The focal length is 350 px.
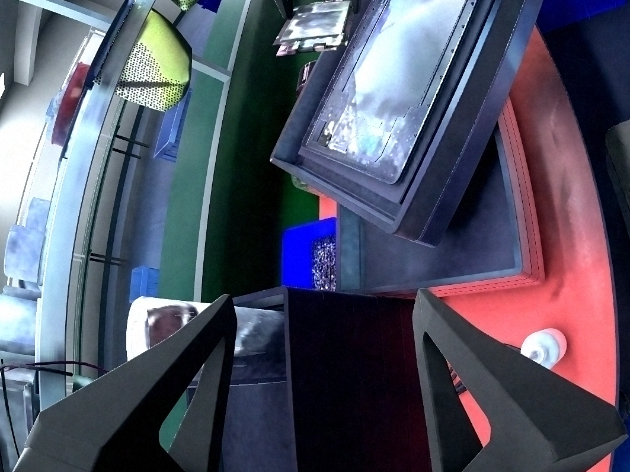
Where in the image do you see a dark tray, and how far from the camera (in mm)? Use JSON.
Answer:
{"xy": [505, 64], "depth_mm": 252}

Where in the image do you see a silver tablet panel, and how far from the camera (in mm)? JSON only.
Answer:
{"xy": [359, 132], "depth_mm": 336}

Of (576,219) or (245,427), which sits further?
(245,427)

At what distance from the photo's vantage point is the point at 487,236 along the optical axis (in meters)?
0.32

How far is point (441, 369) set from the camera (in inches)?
3.79

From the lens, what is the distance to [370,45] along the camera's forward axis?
1.150 ft

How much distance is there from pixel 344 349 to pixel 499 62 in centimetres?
29.3

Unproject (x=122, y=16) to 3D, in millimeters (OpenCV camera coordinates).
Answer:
(-315, -345, 419)

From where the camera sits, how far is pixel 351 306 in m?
0.32

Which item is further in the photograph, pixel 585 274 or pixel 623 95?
pixel 623 95

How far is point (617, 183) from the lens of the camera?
65.1cm

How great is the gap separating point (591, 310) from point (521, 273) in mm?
132

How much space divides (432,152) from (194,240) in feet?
3.12

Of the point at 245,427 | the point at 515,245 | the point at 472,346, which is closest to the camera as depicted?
the point at 472,346

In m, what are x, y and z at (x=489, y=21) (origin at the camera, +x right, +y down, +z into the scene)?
(0.142, -0.178, 0.222)

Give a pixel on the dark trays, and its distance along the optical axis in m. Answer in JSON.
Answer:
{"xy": [534, 257], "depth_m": 0.295}

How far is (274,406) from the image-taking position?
32.6 centimetres

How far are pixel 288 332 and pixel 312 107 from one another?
279 millimetres

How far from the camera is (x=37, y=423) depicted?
0.139 feet

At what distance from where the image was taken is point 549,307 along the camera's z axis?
31.8 centimetres
